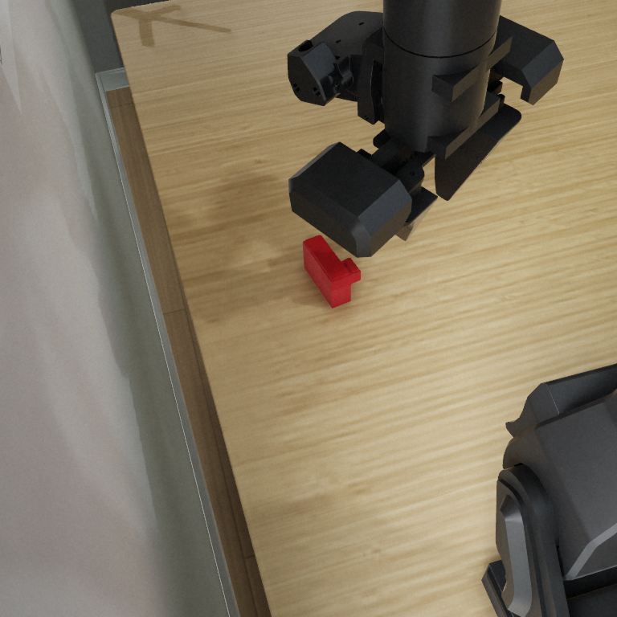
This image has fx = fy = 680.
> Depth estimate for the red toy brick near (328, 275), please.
487 mm
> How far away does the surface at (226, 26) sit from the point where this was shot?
790 mm
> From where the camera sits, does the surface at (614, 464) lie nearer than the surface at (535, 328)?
yes
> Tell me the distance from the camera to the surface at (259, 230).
563 mm
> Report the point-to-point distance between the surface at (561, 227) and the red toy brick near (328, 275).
208 mm
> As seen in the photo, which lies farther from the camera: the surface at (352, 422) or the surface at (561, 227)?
the surface at (561, 227)
